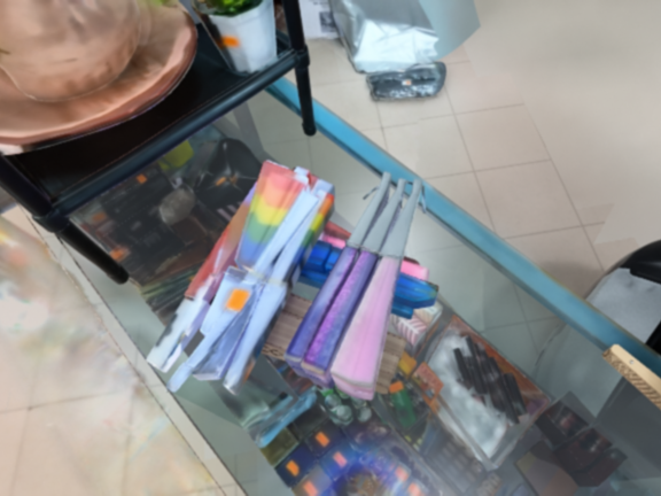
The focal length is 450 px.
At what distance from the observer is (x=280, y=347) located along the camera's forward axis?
43.7 centimetres

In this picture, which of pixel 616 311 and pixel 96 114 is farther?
pixel 616 311

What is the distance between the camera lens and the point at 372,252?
0.408 m

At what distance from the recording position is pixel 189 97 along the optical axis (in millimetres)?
505

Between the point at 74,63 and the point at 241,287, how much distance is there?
0.240 m

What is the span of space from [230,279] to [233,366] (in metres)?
0.078

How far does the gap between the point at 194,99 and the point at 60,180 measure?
0.154 m

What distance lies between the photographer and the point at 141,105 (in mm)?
411

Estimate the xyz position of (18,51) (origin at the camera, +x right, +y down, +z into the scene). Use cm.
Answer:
(-25.0, -15.9, 39.0)

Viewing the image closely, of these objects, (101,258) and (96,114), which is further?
(101,258)

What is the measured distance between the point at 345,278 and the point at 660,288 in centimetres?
99.5

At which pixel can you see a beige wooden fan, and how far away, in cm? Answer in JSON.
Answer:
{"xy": [627, 369], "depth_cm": 41.3}

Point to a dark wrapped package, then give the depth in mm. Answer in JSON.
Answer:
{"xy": [397, 86], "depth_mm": 1909}

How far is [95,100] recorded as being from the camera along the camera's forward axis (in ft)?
1.450

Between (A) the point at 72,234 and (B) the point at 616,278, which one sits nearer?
(A) the point at 72,234

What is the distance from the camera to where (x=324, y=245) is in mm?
480

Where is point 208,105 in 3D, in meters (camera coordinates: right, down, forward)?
(-0.122, -0.144, 0.470)

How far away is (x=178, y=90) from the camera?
513 mm

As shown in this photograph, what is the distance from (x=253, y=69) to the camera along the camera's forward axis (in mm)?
504
